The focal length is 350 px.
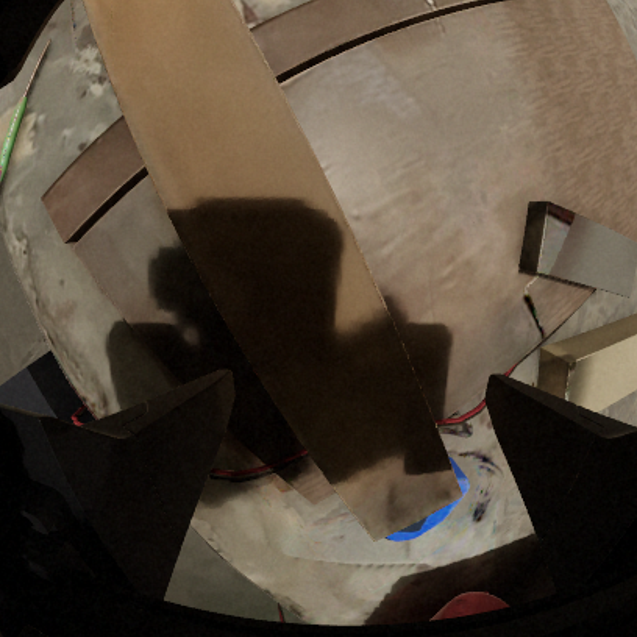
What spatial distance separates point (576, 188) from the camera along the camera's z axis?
0.174m

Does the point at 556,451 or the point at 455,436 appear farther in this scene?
the point at 455,436

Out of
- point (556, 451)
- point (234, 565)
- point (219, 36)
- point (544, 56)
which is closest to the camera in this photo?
point (556, 451)

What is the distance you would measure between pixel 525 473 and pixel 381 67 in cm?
18.8

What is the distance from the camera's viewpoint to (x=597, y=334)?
21.6cm

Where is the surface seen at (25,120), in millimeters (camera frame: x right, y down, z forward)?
(-189, -126, 140)

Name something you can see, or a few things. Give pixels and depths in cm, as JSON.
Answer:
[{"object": "grey rectangular block", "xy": [562, 233], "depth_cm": 16.2}, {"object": "long light wooden plank", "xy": [347, 395], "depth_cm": 13.4}, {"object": "brown wooden board", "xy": [316, 28], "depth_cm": 13.3}, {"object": "pale rectangular block", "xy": [578, 364], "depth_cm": 19.3}]

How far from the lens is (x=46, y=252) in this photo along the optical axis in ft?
0.541

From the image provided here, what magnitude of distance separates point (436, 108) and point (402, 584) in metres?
0.413

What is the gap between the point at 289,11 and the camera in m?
0.128

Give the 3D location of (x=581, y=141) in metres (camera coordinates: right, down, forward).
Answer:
(0.176, -0.123, 0.166)

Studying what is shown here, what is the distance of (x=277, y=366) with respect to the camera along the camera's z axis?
5.01 inches

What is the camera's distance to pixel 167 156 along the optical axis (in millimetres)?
104

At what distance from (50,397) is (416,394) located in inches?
9.59

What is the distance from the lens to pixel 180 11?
3.50 inches

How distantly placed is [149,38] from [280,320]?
0.404 ft

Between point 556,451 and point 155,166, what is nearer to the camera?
point 556,451

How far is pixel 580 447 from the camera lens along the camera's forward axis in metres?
0.058
